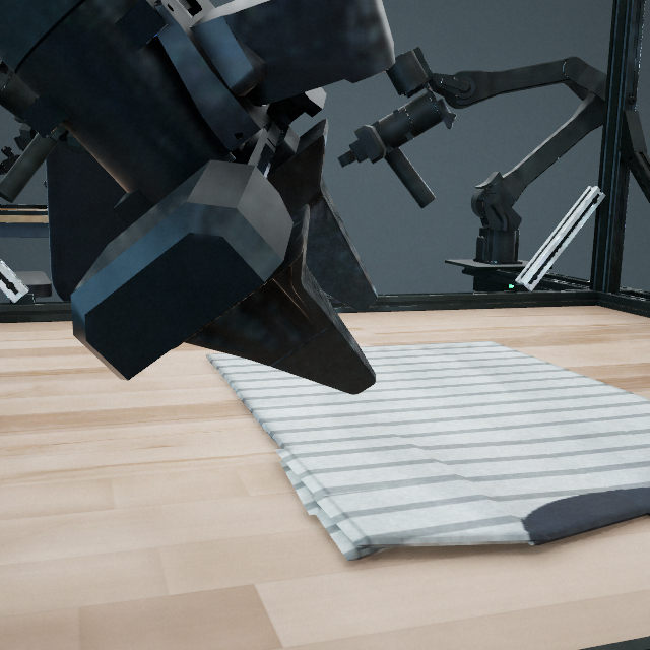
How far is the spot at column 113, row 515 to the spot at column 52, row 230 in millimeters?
~1614 millimetres.
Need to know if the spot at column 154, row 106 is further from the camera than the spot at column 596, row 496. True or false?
False.
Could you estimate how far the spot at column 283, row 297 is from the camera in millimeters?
~260 millimetres.
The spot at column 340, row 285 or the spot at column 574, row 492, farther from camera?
The spot at column 574, row 492.
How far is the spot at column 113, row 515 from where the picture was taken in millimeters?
~374 millimetres.
